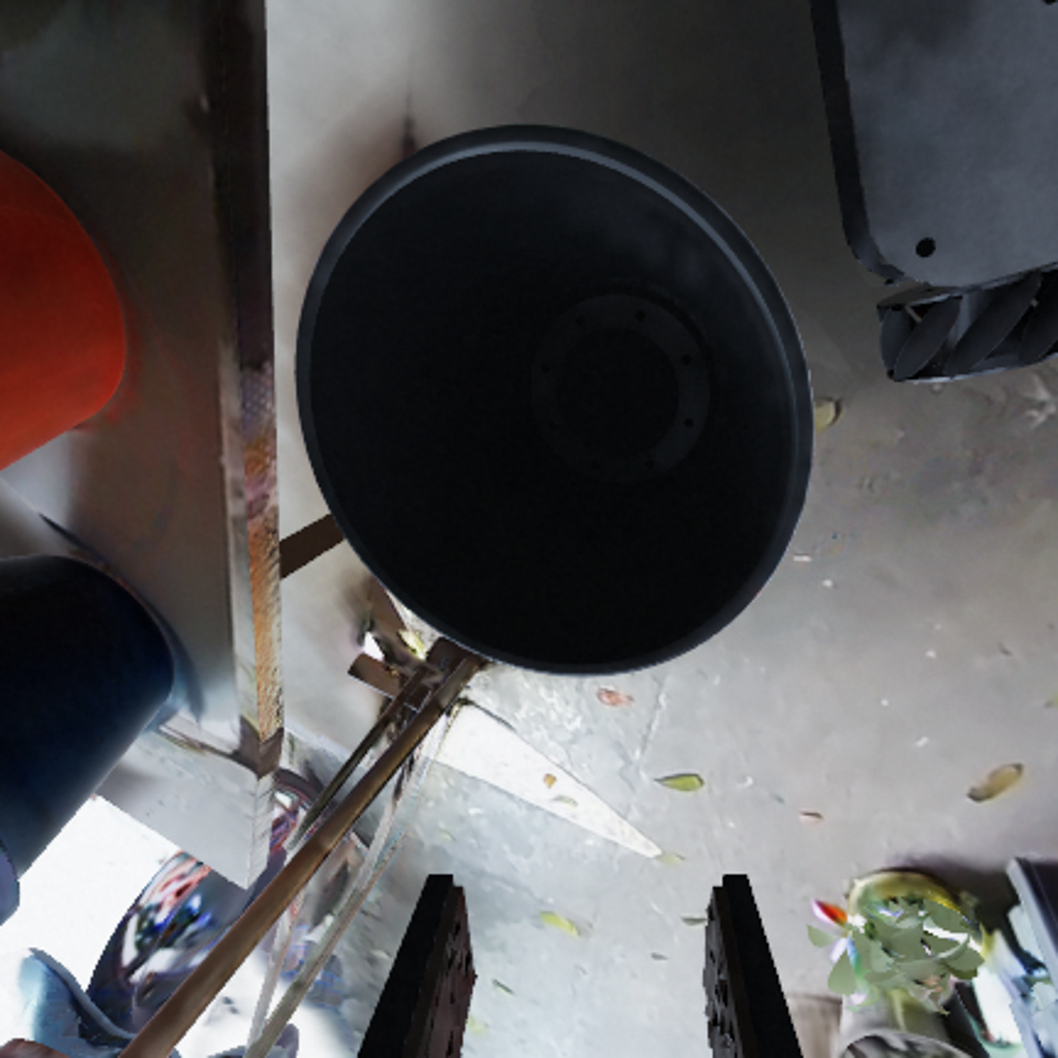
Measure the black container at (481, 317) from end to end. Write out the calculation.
True size ≈ 29.1 cm
Edge pixels: (355, 200), (754, 599)
Size in the image = √((754 - 355)² + (599 - 200)²) = 564 px
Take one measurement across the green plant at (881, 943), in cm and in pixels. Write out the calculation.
True size ≈ 31.1 cm
Edge pixels: (810, 942), (981, 946)
Size in the image = √((981 - 810)² + (946 - 942)²) = 171 px
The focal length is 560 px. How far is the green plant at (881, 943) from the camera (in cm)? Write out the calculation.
Distance = focal length · true size / size in the image = 560 · 31.1 / 171 = 101.8 cm
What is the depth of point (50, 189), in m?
0.351
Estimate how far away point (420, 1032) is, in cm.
7.5
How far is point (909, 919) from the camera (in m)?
0.976
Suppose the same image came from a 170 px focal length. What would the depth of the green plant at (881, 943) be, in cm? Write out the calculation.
Distance = focal length · true size / size in the image = 170 · 31.1 / 171 = 30.9 cm
